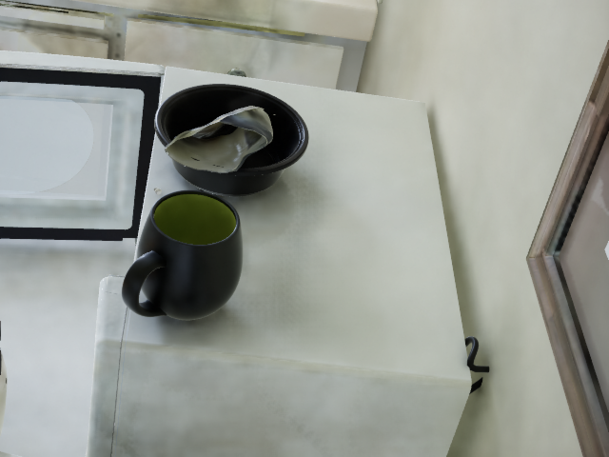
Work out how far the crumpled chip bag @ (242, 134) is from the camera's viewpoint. roughly 1.34 meters
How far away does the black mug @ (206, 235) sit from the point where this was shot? roughly 1.19 meters
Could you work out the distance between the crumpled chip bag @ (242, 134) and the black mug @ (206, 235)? roughly 0.19 meters
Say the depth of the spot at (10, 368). roughly 1.49 meters
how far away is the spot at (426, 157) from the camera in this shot roughly 1.47 meters
